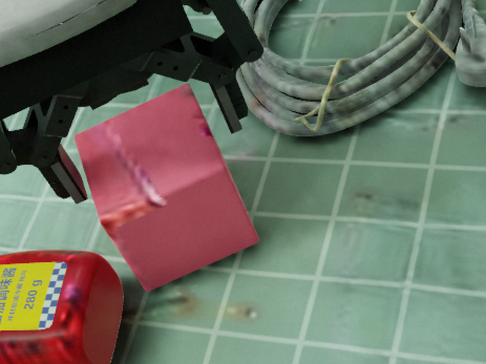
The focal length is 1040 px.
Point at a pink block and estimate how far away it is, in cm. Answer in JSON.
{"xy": [190, 220], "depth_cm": 55.8}
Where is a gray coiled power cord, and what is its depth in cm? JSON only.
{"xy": [432, 17], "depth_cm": 61.7}
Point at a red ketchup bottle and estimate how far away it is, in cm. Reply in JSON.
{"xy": [29, 312], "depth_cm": 55.1}
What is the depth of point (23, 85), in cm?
40.9
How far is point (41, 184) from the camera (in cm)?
67.3
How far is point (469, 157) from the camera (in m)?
0.576
